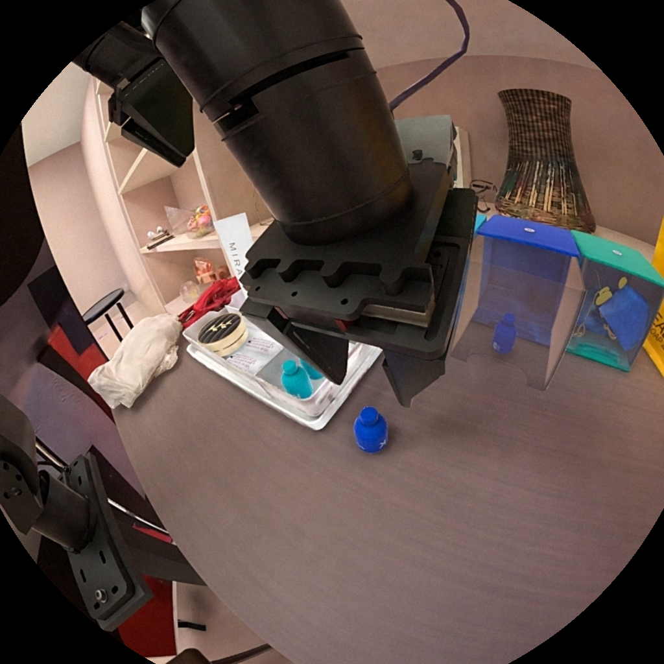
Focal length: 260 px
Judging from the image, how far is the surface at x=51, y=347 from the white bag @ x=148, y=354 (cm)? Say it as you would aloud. forty-eight centimetres
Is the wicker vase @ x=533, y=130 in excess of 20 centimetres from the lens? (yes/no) yes
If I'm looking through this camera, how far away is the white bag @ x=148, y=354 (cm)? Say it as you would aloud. thirty-two centimetres
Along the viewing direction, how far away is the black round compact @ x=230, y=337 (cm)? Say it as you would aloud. thirty-two centimetres
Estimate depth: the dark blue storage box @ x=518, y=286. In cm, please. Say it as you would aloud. seventeen centimetres
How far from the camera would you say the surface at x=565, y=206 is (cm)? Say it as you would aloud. thirty-six centimetres
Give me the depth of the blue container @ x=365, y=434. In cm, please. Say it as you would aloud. eighteen centimetres
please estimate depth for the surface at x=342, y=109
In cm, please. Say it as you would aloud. five centimetres
